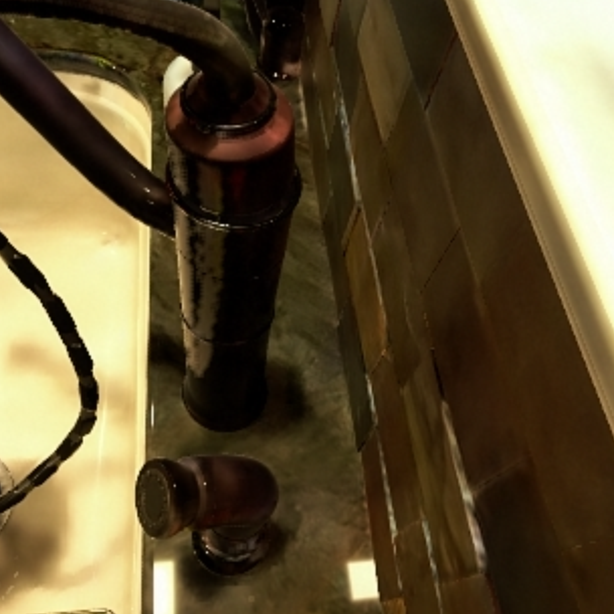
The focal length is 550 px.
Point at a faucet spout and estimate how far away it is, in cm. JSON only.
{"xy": [29, 89], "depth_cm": 21.3}
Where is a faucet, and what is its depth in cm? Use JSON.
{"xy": [231, 253], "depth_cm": 21.4}
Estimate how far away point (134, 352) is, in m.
0.606
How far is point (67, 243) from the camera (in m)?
0.668
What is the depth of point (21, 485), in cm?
33.1
